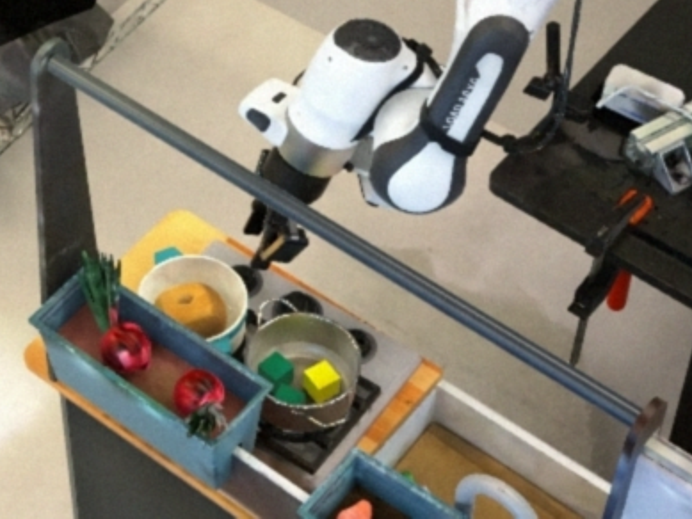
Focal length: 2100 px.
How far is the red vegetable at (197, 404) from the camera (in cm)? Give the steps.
Real span ≈ 4.8 cm
Edge pixels: (181, 412), (223, 394)
Span in pixels = sqrt((223 - 181)^2 + (412 - 394)^2) = 46 px
Depth = focal length * real span / span in pixels = 2100 * 4.8 / 46 = 219.1 cm
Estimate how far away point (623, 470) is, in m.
1.773
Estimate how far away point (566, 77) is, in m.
2.036
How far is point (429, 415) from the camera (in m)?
2.438
